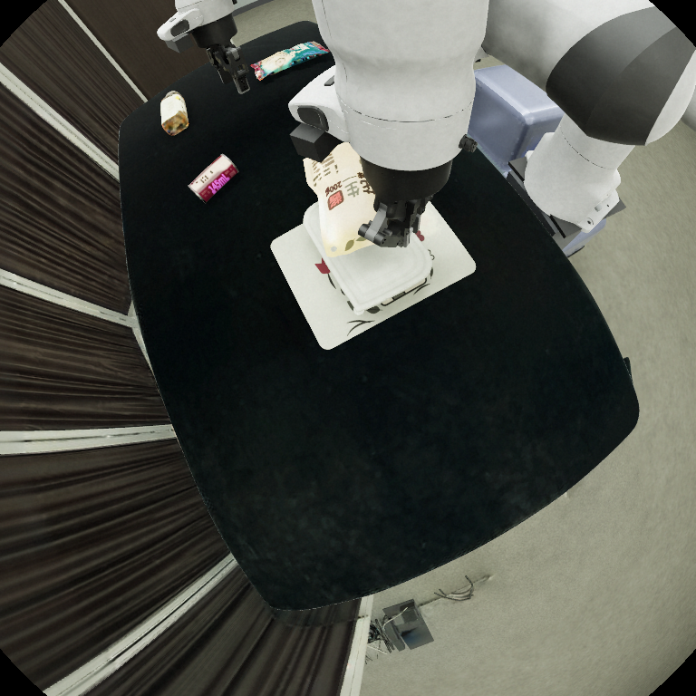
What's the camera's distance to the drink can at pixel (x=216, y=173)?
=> 0.482 metres.
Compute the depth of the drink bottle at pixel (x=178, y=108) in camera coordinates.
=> 0.537 metres.
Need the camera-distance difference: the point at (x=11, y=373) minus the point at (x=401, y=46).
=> 0.405 metres.
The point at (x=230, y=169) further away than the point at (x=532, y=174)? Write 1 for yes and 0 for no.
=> 1
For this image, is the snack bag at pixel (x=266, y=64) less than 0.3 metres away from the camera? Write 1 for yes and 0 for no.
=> 0
